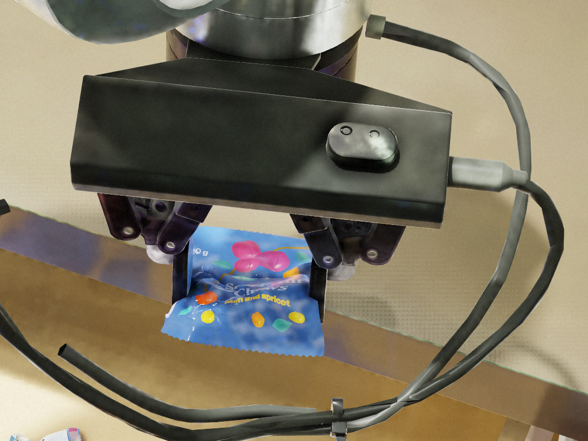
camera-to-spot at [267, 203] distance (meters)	0.75
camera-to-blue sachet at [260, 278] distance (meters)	0.93
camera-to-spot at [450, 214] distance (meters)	1.01
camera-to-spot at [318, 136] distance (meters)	0.75
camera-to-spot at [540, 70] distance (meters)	1.06
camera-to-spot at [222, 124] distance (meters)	0.75
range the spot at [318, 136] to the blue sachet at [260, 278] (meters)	0.19
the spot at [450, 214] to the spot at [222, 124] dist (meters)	0.28
